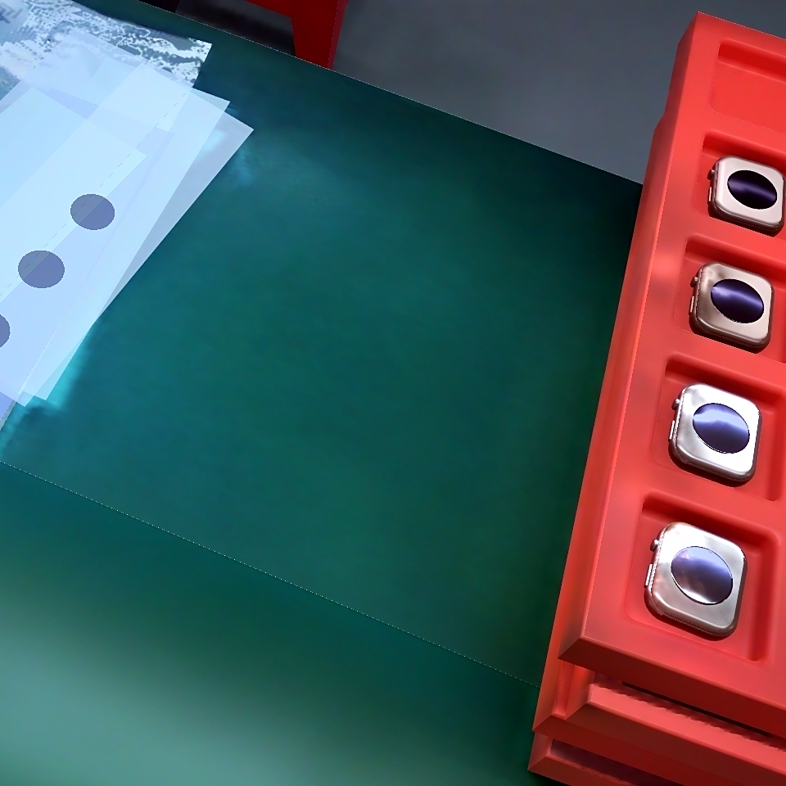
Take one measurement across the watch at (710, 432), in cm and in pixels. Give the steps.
Real size ~ 3.9 cm
Endpoints: (673, 419), (758, 450)
Apparent size = sqrt((758 - 673)**2 + (450 - 419)**2) = 90 px
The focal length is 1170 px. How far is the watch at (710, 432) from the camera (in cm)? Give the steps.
Depth = focal length * real size / apparent size = 1170 * 3.9 / 90 = 50.7 cm
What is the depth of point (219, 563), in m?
0.57
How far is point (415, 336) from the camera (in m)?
0.66
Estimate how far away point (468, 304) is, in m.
0.67
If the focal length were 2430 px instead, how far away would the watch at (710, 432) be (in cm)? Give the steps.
Depth = focal length * real size / apparent size = 2430 * 3.9 / 90 = 105.3 cm
